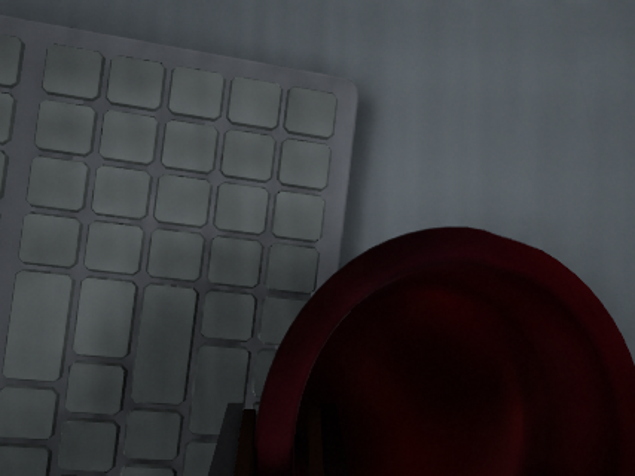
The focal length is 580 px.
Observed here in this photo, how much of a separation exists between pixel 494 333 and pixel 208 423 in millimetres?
96

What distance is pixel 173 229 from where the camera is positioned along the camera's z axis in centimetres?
19.0

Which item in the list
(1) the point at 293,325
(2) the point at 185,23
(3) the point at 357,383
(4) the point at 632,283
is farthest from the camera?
(4) the point at 632,283

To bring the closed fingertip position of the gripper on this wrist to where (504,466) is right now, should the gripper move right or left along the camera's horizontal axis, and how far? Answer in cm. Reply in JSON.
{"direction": "right", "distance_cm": 6.1}

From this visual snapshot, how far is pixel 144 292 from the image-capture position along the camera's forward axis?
7.34 inches

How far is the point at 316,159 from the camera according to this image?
0.657 feet

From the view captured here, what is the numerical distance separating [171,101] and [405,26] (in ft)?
0.316

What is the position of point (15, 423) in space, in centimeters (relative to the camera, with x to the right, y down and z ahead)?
(-9.4, 5.7, 17.7)

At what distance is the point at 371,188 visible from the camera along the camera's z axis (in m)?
0.221

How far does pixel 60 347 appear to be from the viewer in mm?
180

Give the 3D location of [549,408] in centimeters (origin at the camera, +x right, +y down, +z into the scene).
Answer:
(6.6, 4.9, 16.8)

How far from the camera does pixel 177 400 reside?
0.618 feet

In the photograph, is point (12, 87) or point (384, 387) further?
point (12, 87)

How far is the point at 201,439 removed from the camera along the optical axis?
0.626ft

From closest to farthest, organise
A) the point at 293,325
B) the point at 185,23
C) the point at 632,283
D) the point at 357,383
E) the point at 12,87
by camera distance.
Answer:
the point at 293,325, the point at 357,383, the point at 12,87, the point at 185,23, the point at 632,283

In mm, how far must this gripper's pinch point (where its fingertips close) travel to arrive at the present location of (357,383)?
27

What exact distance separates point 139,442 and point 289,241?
82mm

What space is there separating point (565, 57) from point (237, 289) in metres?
0.159

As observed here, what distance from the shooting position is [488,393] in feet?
0.544

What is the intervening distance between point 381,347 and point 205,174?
0.082 m

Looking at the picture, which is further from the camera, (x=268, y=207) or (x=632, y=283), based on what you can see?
(x=632, y=283)

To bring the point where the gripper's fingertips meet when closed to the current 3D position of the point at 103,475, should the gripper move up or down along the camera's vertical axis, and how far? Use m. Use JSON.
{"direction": "down", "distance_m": 0.030}

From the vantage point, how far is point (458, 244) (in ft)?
0.461

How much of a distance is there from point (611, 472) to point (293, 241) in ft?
0.370

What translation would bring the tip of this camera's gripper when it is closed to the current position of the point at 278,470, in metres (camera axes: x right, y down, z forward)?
(0.000, 0.003, -0.015)

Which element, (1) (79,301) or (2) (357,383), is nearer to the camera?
(2) (357,383)

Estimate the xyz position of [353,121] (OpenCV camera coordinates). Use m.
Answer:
(0.013, -0.041, 0.205)
